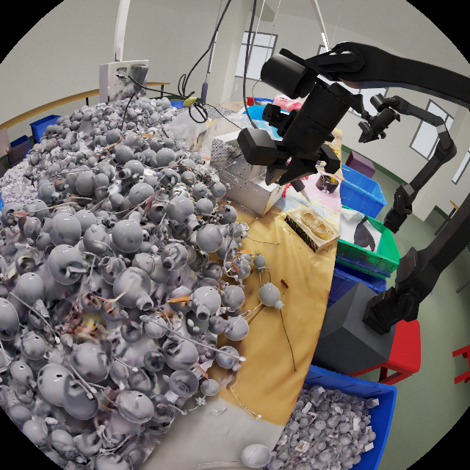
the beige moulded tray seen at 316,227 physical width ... 12.1 cm
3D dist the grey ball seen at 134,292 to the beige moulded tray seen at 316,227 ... 43.0 cm
